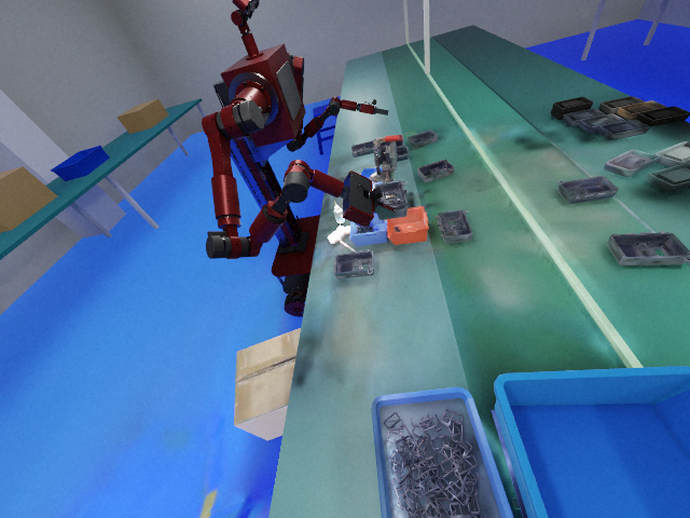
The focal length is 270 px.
1. From the camera, how far is the red bin at x=415, y=232 in inches?
36
2. I need to know which of the dark grey housing at x=431, y=168 and the spot at x=366, y=198 is farther from the camera.
dark grey housing at x=431, y=168
3. In this picture, how far from the camera is the spot at x=226, y=154 in inches?
33
